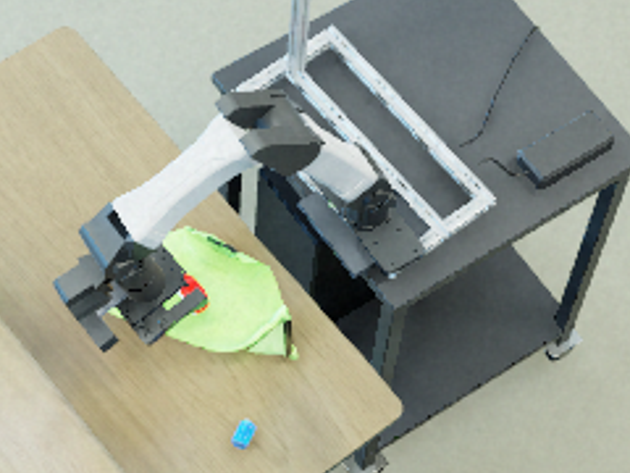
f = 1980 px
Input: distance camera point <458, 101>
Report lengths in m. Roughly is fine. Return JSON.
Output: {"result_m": 3.0}
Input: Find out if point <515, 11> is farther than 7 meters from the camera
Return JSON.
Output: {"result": false}
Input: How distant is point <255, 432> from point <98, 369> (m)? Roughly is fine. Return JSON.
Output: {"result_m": 0.2}
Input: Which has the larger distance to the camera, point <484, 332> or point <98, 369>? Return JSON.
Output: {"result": "point <484, 332>"}
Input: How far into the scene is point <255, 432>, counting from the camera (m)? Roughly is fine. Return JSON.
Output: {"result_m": 2.7}
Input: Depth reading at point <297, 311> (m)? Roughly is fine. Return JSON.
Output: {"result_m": 2.8}
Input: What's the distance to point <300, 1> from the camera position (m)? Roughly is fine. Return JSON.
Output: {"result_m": 2.8}
